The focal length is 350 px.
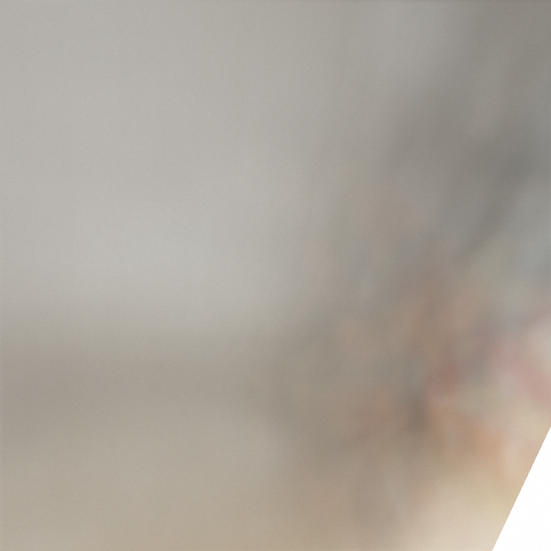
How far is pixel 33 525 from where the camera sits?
439 millimetres

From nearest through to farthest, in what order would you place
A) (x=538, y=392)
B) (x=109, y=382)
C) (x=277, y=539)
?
(x=109, y=382) → (x=277, y=539) → (x=538, y=392)

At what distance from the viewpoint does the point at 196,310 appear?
1.308 feet

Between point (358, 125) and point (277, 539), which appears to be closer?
point (358, 125)

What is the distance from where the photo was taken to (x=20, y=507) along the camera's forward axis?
425 mm

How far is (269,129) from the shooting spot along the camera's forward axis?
353 millimetres

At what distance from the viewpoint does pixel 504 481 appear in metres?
0.70

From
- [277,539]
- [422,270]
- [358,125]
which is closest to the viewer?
[358,125]

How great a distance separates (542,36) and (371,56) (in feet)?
0.70

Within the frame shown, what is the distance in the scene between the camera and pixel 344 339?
1.541 ft

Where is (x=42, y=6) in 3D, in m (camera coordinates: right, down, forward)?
(-0.182, -0.211, 0.276)

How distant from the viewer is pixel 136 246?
0.36m

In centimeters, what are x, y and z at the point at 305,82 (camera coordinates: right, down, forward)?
(3.0, -19.0, 34.7)

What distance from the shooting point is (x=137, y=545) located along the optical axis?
19.56 inches

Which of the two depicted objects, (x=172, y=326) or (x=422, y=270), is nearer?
(x=172, y=326)

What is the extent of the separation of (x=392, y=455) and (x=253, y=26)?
24.34 inches

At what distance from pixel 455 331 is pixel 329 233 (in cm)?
26.5

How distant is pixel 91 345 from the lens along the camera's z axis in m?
0.38

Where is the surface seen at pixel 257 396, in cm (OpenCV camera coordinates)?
(-2.4, 15.9, 46.4)

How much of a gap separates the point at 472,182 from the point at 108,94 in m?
0.41

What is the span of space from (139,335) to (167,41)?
0.944 feet

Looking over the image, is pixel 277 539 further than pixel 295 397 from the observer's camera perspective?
Yes

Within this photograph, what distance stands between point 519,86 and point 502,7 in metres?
0.09
